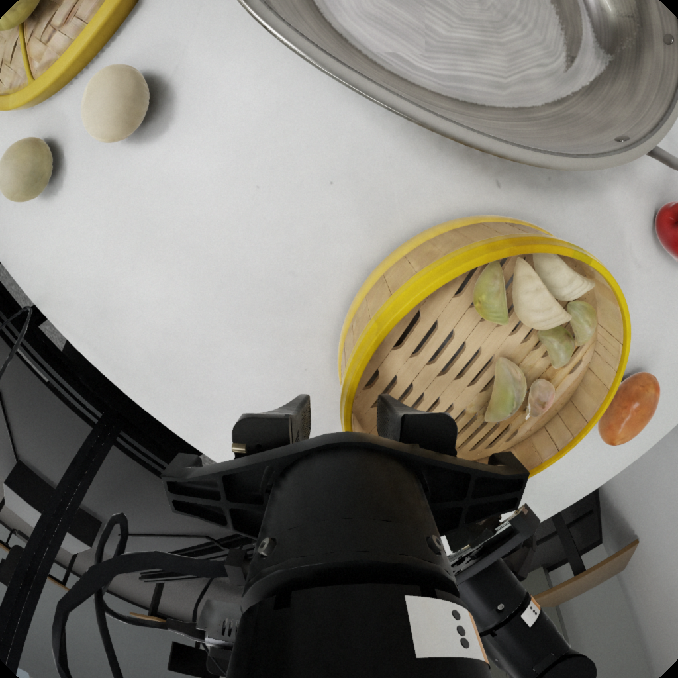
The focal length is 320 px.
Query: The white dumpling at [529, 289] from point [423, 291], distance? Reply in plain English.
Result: I'd say 78 mm.
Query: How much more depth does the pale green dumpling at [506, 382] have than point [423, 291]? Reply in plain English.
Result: I'd say 54 mm.
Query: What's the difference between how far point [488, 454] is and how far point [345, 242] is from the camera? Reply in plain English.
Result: I'd say 71 mm.
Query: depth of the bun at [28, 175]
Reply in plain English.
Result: Close to 127 mm.
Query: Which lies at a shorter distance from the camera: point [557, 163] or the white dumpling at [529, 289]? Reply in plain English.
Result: Point [557, 163] is the nearer one.
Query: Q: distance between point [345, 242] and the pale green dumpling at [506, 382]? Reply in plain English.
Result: 143 mm
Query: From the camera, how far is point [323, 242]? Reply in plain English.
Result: About 197 mm.
